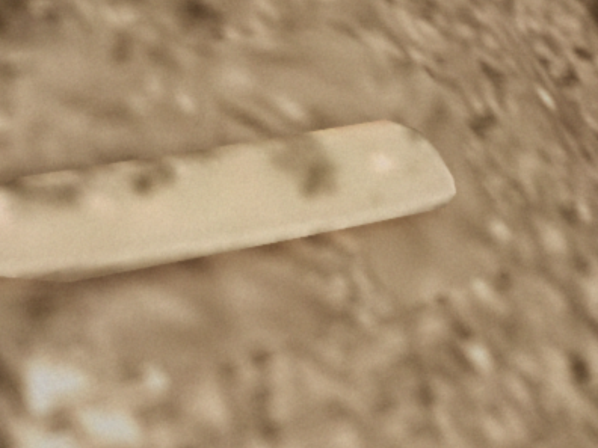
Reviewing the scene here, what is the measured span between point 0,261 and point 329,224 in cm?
4.7

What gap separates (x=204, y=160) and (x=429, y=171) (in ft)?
0.121

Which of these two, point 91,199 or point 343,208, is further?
point 343,208

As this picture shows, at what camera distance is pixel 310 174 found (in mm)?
161

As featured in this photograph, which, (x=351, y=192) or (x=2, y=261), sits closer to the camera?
(x=2, y=261)

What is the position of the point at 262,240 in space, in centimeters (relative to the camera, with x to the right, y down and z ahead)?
(-0.5, 0.2, 15.1)

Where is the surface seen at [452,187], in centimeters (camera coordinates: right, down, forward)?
(2.3, -0.5, 17.5)

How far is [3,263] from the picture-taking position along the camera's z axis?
130mm

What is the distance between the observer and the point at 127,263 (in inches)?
5.47

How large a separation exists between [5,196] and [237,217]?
1.18 inches

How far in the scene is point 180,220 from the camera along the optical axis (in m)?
0.145

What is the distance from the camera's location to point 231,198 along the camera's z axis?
151 mm

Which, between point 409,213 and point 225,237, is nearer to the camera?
point 225,237

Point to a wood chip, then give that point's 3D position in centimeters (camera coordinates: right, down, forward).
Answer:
[49,211], at (-2.9, -0.1, 13.6)

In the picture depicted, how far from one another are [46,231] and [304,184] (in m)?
0.039

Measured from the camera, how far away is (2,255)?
0.131m

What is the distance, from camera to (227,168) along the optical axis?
15.5 cm

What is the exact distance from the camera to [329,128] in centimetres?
17.2
